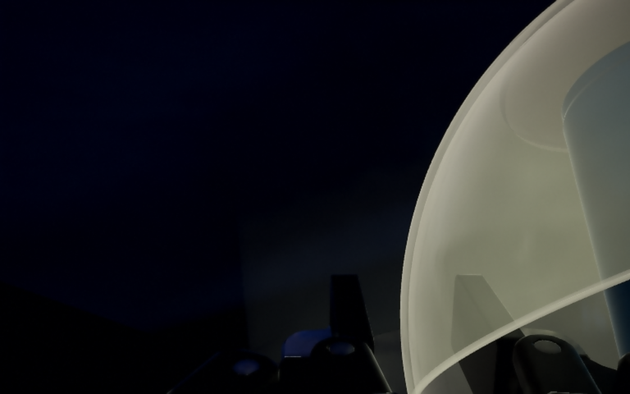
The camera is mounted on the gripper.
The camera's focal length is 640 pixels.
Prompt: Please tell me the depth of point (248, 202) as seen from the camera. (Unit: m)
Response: Maybe 0.239 m.

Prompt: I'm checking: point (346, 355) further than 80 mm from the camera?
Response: yes

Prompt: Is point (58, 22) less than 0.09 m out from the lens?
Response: no

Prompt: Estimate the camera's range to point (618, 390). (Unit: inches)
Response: About 4.7 in from the camera.

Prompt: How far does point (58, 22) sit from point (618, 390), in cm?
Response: ~14.4 cm

